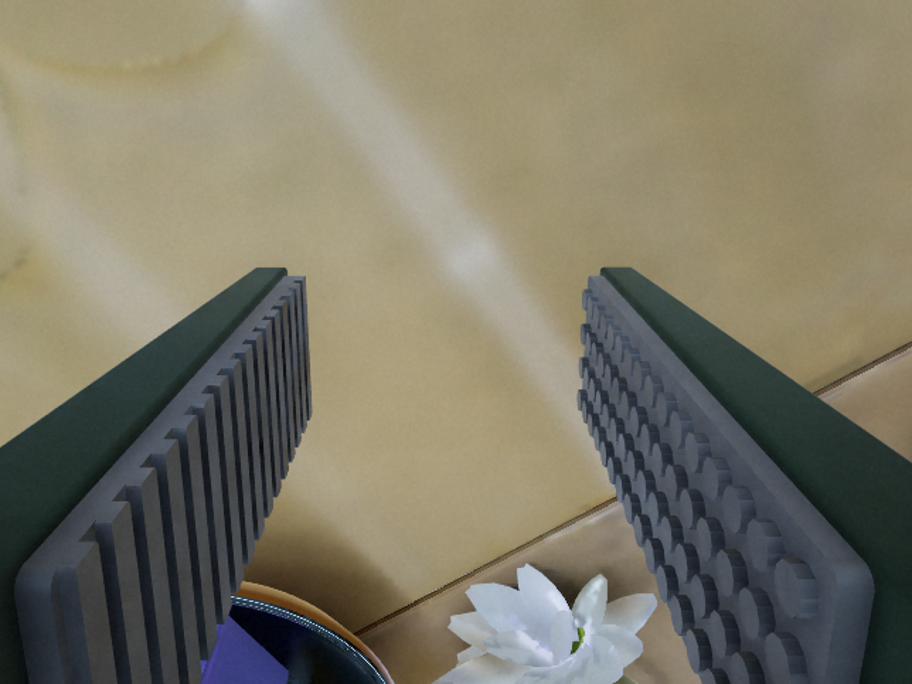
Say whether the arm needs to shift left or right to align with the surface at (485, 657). Right, judging by the image.
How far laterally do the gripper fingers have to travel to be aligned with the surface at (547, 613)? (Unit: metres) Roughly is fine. For the surface at (547, 613): 0.03 m to the right.
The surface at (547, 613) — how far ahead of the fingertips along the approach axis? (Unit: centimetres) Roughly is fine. Estimated 7 cm.
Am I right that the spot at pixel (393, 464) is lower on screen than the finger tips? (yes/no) Yes.
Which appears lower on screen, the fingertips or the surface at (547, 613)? The surface at (547, 613) is lower in the picture.
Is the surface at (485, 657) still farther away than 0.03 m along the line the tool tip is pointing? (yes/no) yes
